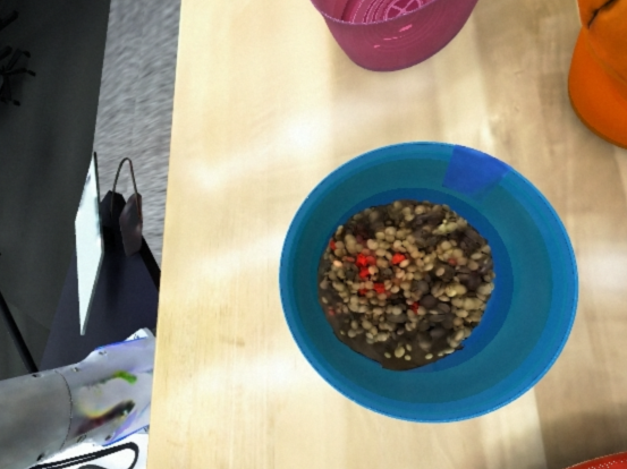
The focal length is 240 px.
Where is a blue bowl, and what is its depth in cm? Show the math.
Position in the image: (526, 316)
Opposite edges: (428, 141), (428, 422)
Size in pixels = 422 − 141 = 281 px
Actual size ≈ 12.0 cm
Distance = focal length × actual size / size in pixels = 240 × 12.0 / 281 = 10.2 cm
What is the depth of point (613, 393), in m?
0.115
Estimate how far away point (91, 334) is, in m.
0.579
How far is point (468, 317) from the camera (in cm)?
12.2
